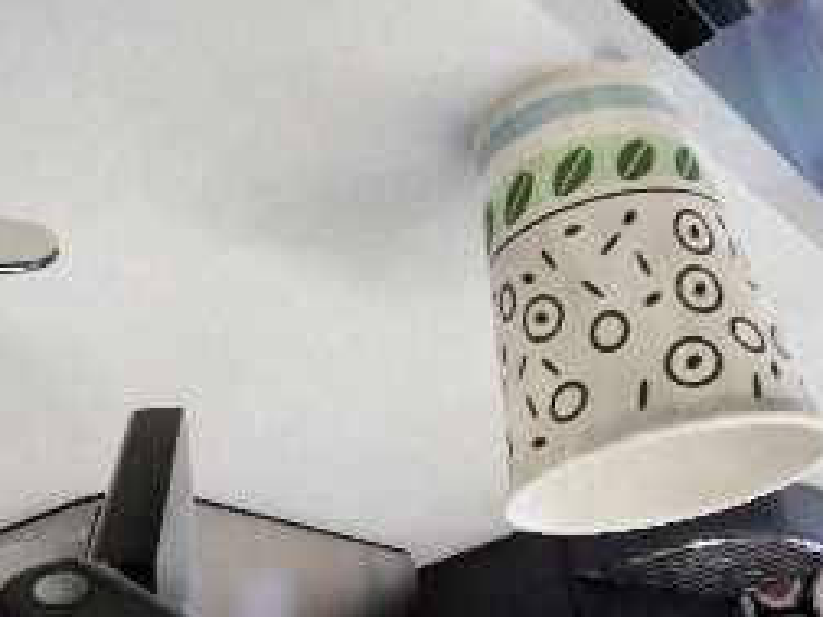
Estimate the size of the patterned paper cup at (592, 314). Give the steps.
Physical span ≈ 13.2 cm
Edge pixels: (489, 107), (693, 515)
Span in pixels = sqrt((693 - 489)^2 + (515 - 107)^2) = 456 px
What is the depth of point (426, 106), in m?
0.365
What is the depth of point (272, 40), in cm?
32.7
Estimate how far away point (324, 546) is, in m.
0.725
